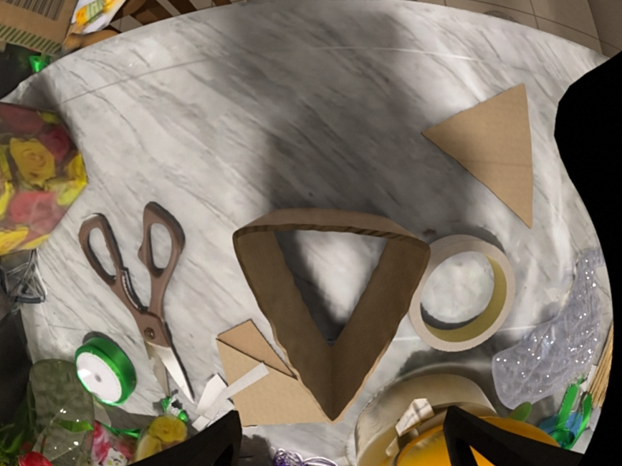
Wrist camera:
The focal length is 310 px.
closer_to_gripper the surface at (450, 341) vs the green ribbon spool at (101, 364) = the surface at (450, 341)
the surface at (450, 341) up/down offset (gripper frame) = 0.026 m down
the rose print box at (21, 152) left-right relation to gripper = left
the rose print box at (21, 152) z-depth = 0.150 m
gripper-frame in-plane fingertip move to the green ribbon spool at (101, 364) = 0.236 m left, 0.069 m down
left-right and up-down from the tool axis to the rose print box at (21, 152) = 0.251 m left, 0.141 m up
